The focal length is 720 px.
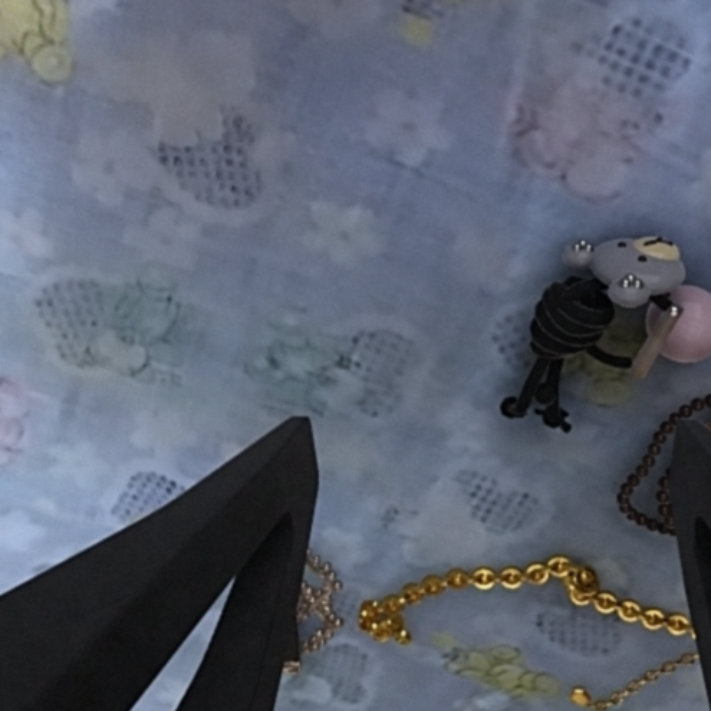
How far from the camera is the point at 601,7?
11.9cm

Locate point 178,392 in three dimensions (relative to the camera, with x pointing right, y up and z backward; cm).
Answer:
(-4.0, -0.7, -18.3)

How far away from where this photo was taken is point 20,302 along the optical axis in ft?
0.59

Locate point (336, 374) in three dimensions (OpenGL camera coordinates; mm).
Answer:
(-3, -3, -171)

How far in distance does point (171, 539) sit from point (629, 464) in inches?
4.73

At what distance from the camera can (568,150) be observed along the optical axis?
0.13 metres

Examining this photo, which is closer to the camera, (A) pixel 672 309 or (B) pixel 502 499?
(A) pixel 672 309

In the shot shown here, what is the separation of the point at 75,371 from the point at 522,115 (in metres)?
0.12

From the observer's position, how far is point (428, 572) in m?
0.20

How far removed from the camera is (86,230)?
0.547 ft

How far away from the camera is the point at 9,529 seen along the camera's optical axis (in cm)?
21.8

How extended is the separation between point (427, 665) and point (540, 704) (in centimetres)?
3.5

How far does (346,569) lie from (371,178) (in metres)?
0.11

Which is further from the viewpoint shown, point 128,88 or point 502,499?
point 502,499

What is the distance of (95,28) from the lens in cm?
14.4

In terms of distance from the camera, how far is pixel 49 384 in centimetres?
19.0
